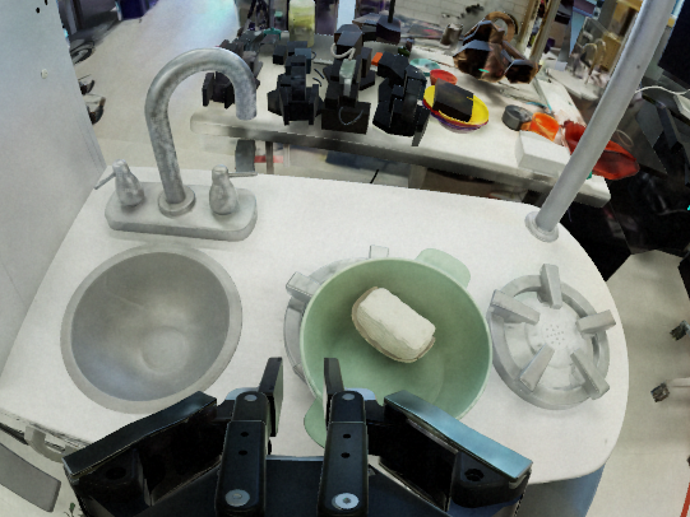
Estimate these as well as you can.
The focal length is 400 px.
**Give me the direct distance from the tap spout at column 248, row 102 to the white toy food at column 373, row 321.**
8.3 in

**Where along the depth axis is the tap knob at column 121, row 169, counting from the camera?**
12.7 in

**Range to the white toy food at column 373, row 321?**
10.1 in

